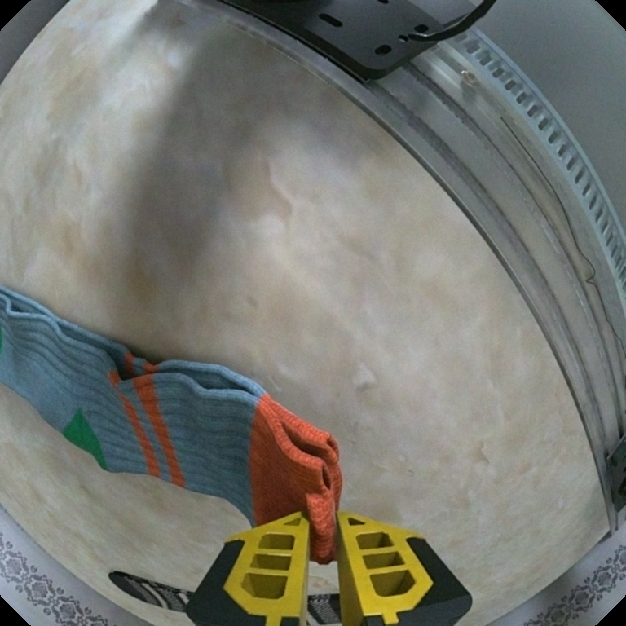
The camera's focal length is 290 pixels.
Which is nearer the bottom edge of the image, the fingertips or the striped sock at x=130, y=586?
the striped sock at x=130, y=586

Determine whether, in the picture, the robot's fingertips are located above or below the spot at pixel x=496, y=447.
below

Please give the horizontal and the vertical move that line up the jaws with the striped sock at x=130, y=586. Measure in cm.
left: 23.7 centimetres, then down: 27.9 centimetres

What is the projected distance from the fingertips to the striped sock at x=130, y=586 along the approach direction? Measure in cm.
5.1 centimetres

